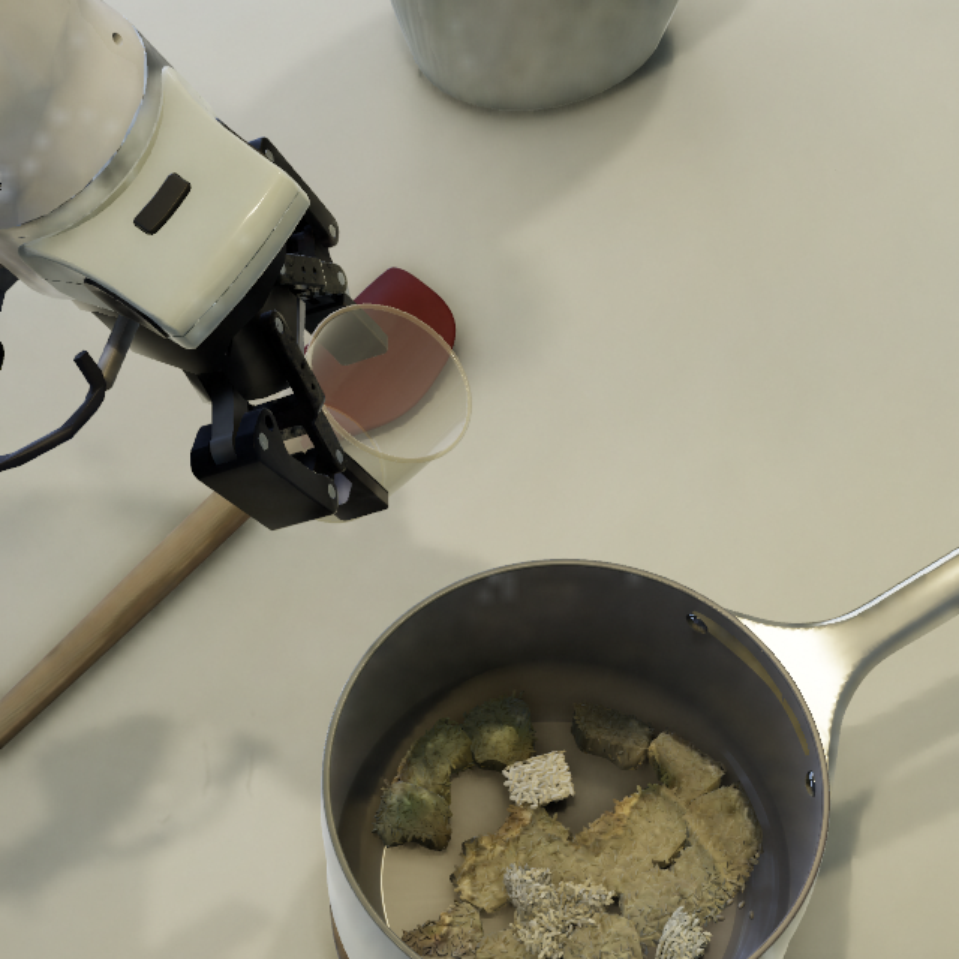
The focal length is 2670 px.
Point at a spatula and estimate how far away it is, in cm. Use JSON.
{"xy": [201, 544], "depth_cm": 122.4}
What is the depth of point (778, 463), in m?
1.267
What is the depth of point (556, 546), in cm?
123.9
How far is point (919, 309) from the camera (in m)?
1.318
